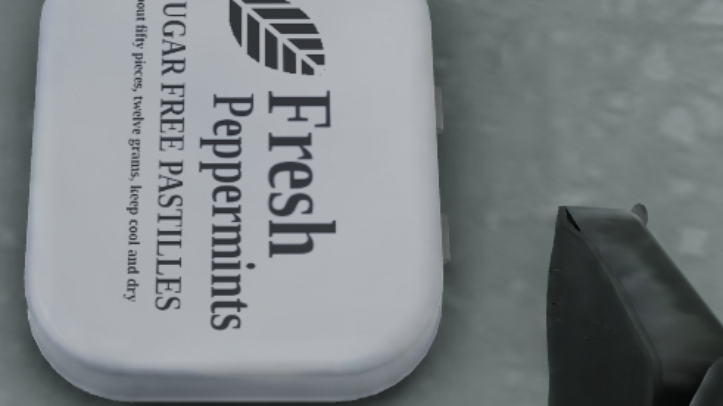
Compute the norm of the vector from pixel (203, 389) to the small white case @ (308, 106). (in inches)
1.4 in
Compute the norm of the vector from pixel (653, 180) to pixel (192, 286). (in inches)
2.5 in
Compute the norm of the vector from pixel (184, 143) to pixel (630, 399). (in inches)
3.9 in
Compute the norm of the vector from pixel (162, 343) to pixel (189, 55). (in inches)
1.5 in
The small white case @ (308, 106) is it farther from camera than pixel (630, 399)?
yes
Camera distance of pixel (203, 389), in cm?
20.0 cm
